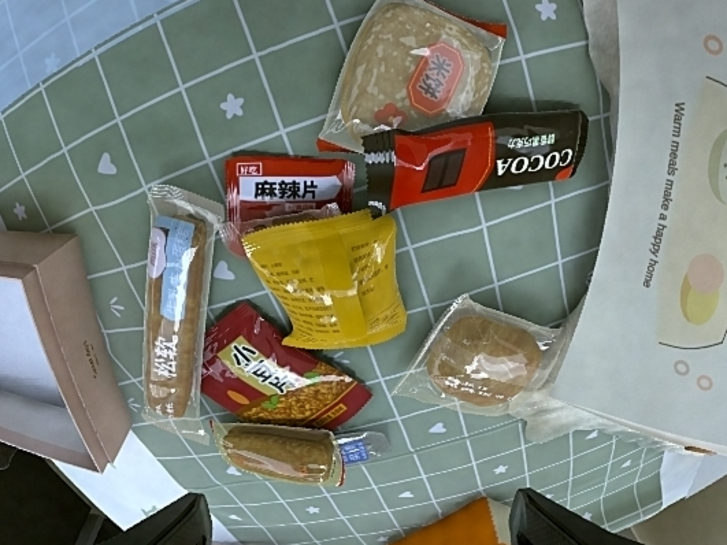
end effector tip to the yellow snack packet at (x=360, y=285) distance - 151 millimeters
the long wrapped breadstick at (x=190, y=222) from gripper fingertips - 188 millimeters
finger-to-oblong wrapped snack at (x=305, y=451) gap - 225 millimeters
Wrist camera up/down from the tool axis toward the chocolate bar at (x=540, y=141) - Up
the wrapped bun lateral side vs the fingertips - Right
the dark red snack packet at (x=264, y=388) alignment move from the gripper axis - Left 69 millimeters / down 68 millimeters
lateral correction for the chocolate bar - Right
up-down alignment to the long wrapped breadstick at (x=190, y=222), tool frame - Up 60 millimeters
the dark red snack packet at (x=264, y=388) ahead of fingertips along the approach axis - 195 millimeters
